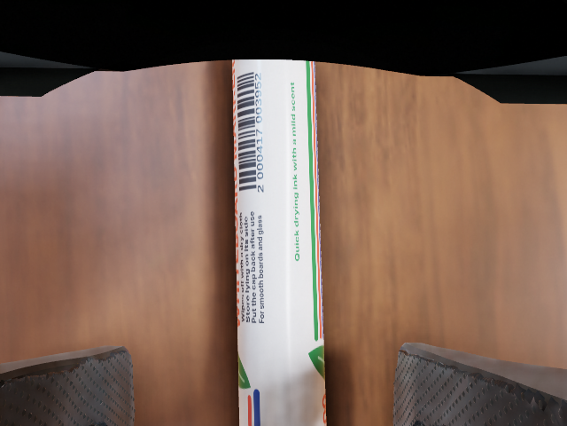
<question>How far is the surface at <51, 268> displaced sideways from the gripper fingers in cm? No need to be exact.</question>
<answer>Left 5 cm</answer>
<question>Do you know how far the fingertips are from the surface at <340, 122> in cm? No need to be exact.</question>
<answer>About 5 cm</answer>
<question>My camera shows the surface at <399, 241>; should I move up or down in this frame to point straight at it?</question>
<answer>Up</answer>
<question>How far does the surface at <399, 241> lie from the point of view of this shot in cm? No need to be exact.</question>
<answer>About 12 cm</answer>
